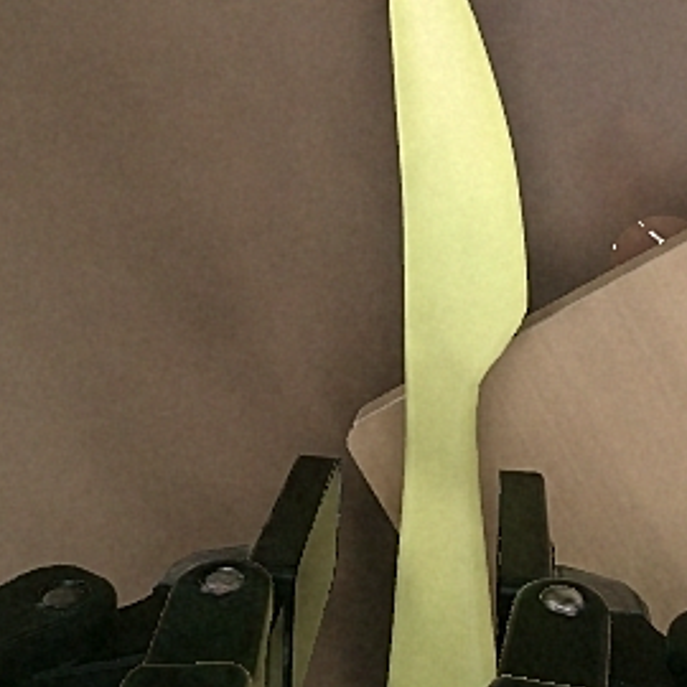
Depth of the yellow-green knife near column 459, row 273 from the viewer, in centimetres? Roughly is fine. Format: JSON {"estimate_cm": 17}
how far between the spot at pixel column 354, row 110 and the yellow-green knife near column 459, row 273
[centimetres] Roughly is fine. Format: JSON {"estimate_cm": 4}
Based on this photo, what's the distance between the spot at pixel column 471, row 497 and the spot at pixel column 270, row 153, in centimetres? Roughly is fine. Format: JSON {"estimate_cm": 8}
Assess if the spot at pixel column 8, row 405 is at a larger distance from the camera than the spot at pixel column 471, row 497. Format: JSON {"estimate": true}
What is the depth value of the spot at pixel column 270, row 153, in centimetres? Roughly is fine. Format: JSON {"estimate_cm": 19}
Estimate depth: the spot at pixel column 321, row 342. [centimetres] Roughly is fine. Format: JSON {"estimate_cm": 20}
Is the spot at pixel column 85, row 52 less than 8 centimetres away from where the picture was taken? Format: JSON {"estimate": false}
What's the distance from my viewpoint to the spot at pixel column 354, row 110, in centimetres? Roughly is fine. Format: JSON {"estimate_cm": 19}
